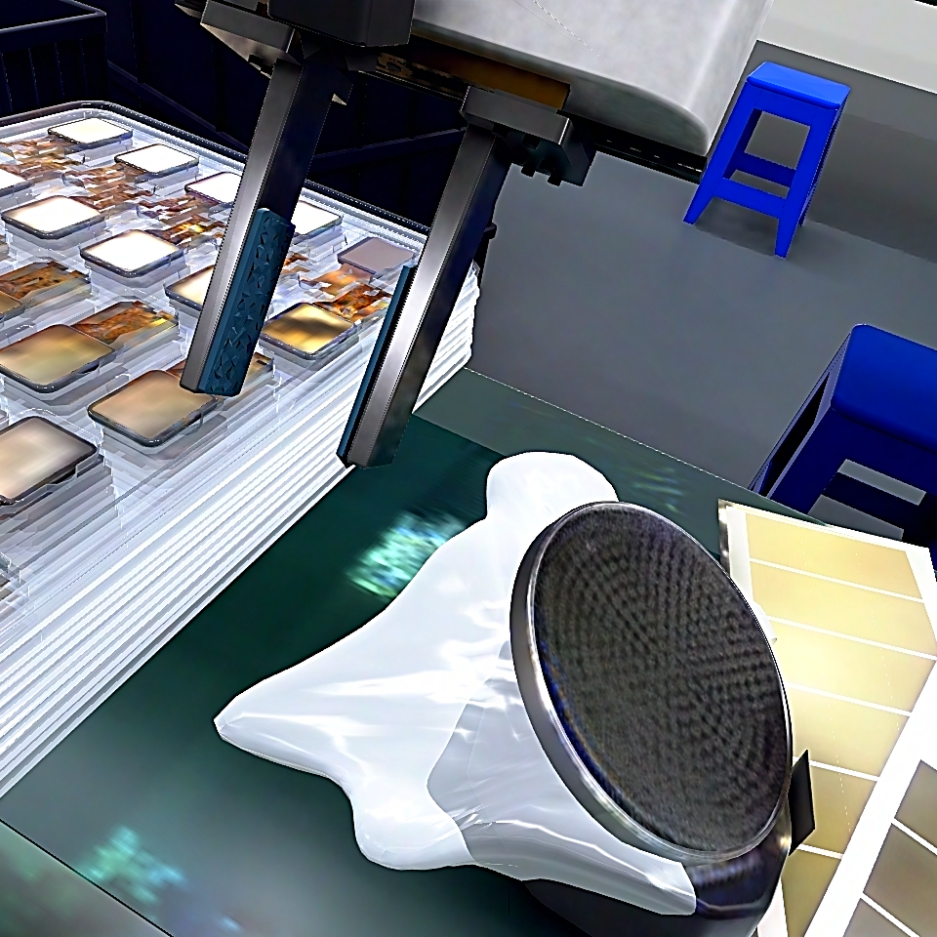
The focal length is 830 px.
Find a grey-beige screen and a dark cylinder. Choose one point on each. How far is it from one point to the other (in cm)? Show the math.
Grey-beige screen: at (6, 461), depth ≈ 28.3 cm
Dark cylinder: at (613, 783), depth ≈ 21.8 cm
Gap in the image plane ≈ 21.6 cm
Depth gap = 28.3 - 21.8 = 6.5 cm
Straight-line distance = sqrt(gap in the image plane^2 + depth gap^2) = sqrt(21.6^2 + 6.5^2) = 22.6 cm
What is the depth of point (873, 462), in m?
1.125
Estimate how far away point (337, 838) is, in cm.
26.8
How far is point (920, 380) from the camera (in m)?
1.190
